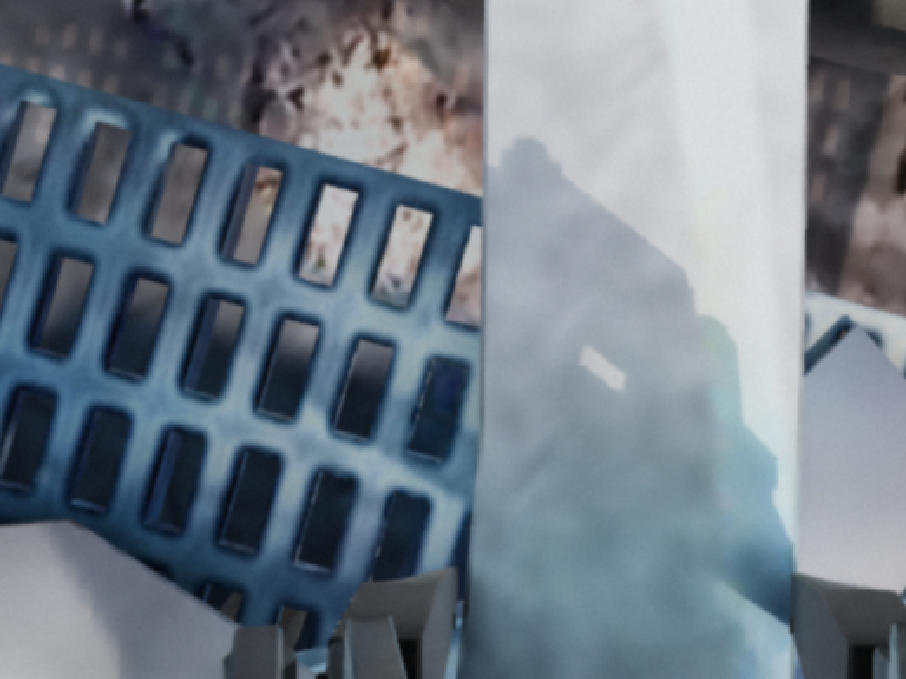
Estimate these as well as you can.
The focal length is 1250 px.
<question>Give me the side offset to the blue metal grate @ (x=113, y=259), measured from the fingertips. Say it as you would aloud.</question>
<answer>left by twelve centimetres</answer>
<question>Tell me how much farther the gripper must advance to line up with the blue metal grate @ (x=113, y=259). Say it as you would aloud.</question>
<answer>nine centimetres</answer>
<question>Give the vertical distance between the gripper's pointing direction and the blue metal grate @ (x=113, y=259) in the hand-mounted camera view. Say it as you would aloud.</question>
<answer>up by six centimetres</answer>
